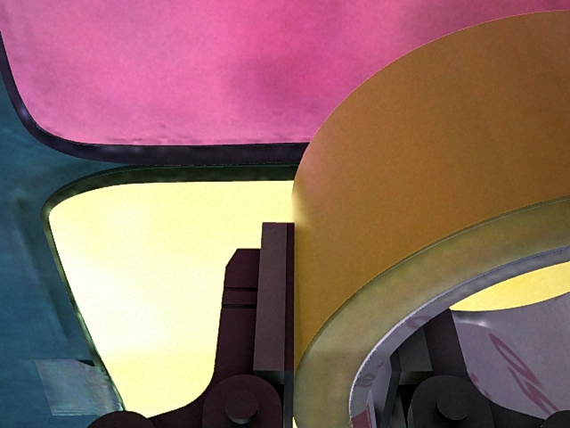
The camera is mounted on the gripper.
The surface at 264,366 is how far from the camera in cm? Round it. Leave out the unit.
10
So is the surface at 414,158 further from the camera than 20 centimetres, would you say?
no
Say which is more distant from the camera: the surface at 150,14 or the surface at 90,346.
surface at 90,346
